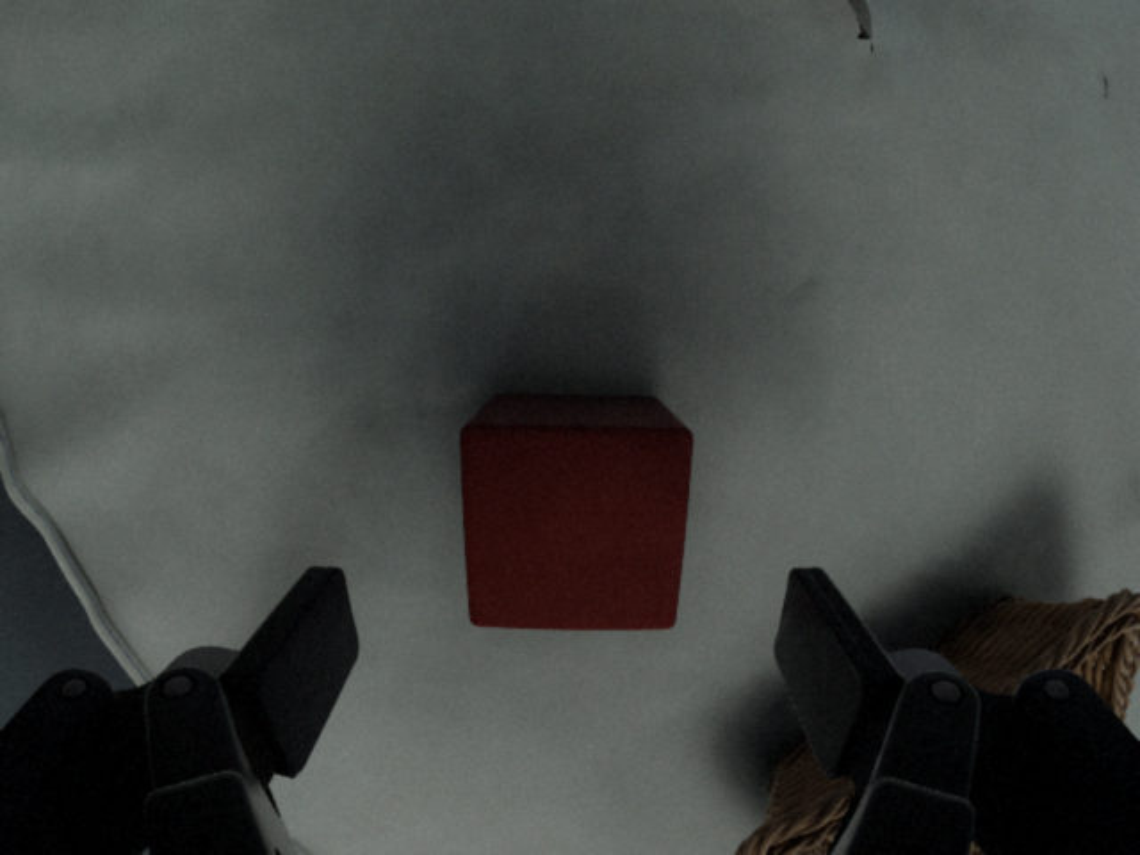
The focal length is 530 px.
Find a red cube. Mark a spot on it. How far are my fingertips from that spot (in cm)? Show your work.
Where the fingertips would meet: at (563, 584), depth ≈ 11.0 cm
Red cube: at (601, 472), depth ≈ 11.1 cm
Forward = object depth - fingertip depth = 11.1 - 11.0 = 0.1 cm
Right of the fingertips ≈ 0.8 cm
Down from the fingertips ≈ -2.4 cm
Total distance = √(forward² + right² + down²) = √(0.1² + 0.8² + (-2.4)²) = 2.5 cm
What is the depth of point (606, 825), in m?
0.20
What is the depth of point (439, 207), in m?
0.15
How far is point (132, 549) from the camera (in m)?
0.17
